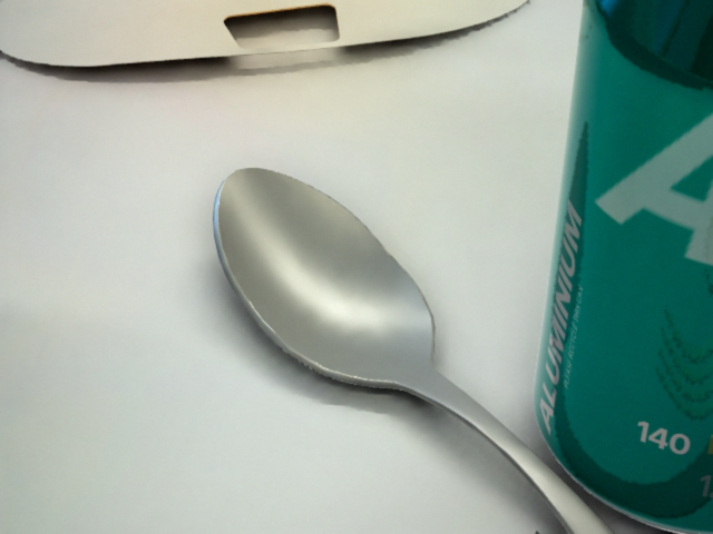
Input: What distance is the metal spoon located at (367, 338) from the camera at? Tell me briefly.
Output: Approximately 39.7 cm.
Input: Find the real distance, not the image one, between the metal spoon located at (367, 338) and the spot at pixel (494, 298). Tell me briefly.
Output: Close to 3.2 cm.
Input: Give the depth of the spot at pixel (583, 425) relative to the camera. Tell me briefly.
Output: That's 34.9 cm.
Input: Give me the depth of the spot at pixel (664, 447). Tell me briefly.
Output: Its depth is about 33.8 cm.
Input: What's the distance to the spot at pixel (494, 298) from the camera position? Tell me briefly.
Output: I'd say 41.2 cm.
